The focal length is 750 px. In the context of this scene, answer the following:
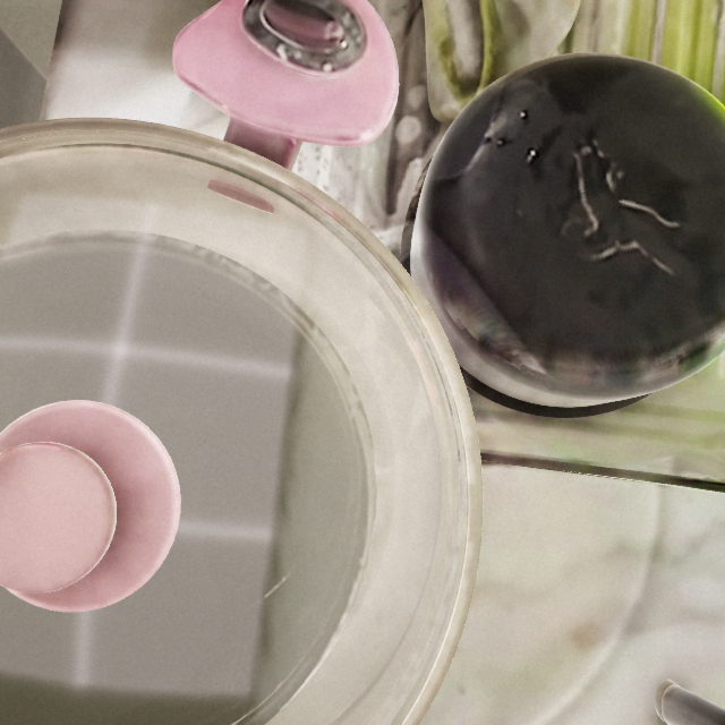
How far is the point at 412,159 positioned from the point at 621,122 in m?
0.124

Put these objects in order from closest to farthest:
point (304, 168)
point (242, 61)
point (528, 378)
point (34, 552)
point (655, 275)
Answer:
point (34, 552), point (242, 61), point (655, 275), point (528, 378), point (304, 168)

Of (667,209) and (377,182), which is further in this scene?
(377,182)

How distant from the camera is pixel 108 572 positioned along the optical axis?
0.223 meters

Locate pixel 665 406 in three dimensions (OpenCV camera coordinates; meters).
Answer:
(0.156, 0.023, 0.386)

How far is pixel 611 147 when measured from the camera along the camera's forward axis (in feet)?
0.998

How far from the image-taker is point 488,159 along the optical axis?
1.009 ft

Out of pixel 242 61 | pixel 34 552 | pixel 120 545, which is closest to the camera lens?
pixel 34 552

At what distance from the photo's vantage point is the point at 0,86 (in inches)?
26.81

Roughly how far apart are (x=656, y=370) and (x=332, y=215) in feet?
0.501

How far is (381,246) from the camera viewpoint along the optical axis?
0.250 meters

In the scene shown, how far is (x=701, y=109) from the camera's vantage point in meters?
0.310

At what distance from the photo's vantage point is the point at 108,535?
0.199m

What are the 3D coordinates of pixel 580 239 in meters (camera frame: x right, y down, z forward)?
(0.088, -0.049, 0.301)

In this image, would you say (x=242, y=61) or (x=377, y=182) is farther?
(x=377, y=182)

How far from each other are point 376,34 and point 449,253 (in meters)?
0.091

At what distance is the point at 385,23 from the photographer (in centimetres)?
41.1

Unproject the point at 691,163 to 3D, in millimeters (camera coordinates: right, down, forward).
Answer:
(134, -81, 305)

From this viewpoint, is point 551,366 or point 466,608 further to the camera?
point 551,366

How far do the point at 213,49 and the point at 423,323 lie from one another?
0.125m

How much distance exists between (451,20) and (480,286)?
0.518 ft

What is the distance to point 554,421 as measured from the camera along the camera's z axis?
0.379 meters

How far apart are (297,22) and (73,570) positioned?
195mm
